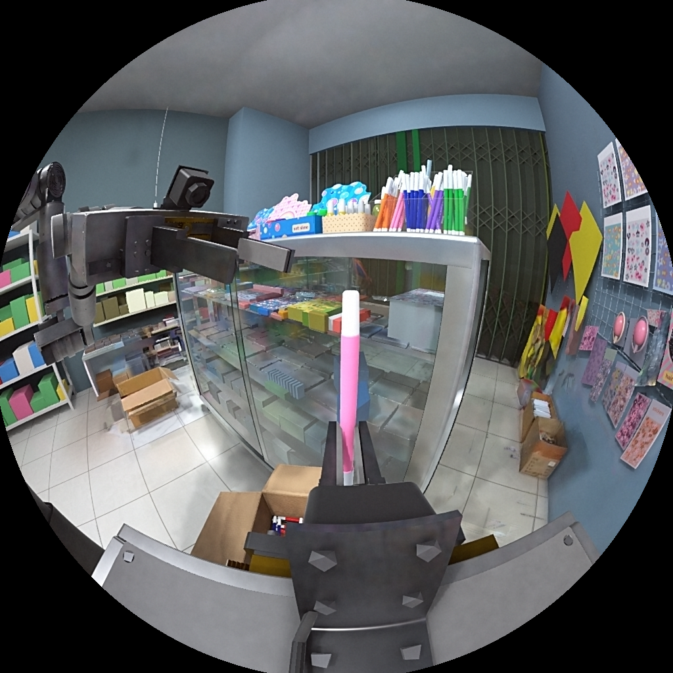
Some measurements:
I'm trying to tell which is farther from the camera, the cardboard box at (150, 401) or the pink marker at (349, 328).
the cardboard box
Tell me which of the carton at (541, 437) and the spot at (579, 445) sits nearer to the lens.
the spot at (579, 445)
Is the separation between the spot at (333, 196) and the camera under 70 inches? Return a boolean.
true
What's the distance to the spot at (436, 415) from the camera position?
about 14.1 inches
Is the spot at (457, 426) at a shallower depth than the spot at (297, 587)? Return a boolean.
false
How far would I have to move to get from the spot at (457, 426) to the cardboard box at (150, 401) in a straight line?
about 83.6 inches
